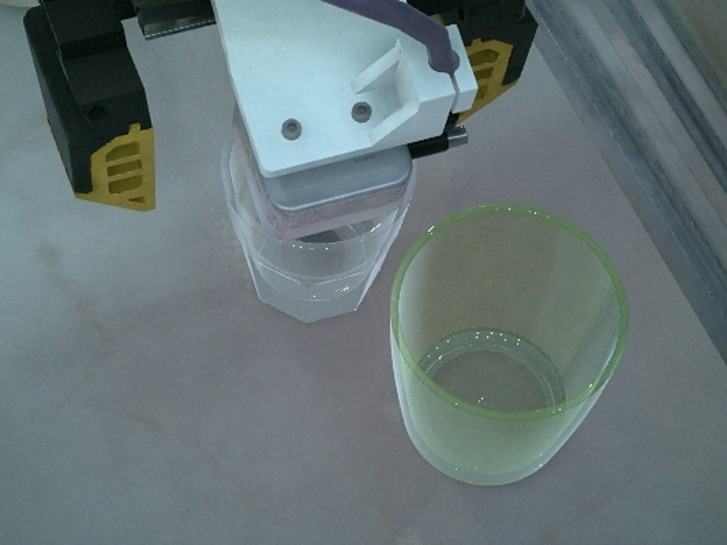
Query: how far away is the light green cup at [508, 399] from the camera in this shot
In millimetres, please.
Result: approx. 763 millimetres
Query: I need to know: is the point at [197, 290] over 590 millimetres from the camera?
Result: yes
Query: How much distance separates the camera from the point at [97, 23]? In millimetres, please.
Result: approx. 660 millimetres
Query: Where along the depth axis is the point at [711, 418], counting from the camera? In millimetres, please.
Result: approx. 769 millimetres
